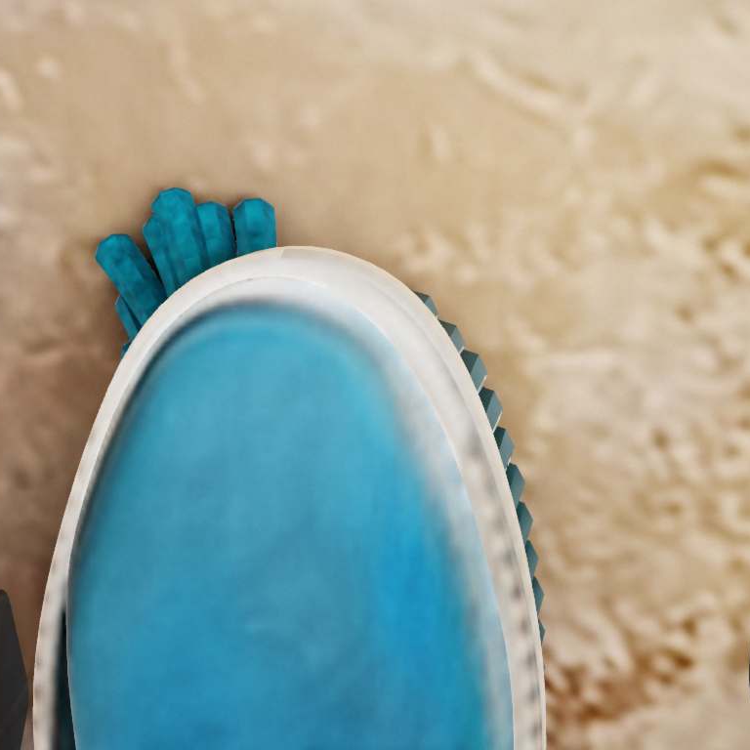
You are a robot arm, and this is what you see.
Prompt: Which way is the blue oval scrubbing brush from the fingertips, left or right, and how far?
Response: 12 millimetres to the left.

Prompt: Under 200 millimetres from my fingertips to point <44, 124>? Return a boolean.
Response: True

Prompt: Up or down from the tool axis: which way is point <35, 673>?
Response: Down.

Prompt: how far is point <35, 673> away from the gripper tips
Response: Roughly 57 millimetres.

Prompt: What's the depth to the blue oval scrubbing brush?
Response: Roughly 132 millimetres.

